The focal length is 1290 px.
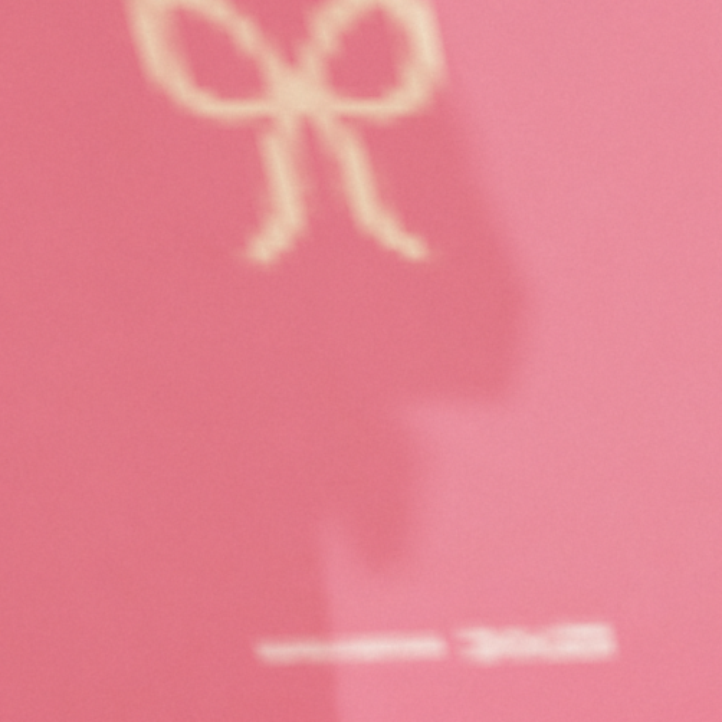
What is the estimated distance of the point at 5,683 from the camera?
15.7 centimetres

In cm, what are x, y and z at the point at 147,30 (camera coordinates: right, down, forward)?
(-2.2, -3.3, 13.5)

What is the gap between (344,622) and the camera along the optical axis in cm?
15.1

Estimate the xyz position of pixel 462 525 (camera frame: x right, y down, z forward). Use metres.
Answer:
(0.012, 0.019, 0.147)

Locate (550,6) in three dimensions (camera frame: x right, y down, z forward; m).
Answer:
(0.019, -0.035, 0.131)

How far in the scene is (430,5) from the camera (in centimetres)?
13.2

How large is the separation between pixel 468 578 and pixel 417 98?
0.054m

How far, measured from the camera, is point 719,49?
0.130 meters

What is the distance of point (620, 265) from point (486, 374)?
0.061 ft

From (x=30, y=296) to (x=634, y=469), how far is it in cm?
6.9

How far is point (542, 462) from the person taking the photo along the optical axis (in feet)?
0.472

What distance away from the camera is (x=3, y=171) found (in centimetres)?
14.0

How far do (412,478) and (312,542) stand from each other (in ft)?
0.046

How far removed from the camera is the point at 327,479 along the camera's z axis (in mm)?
146

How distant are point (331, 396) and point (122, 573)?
0.033 metres

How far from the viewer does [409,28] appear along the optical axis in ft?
0.435

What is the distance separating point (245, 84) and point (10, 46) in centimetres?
2.4

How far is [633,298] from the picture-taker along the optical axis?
13.8cm
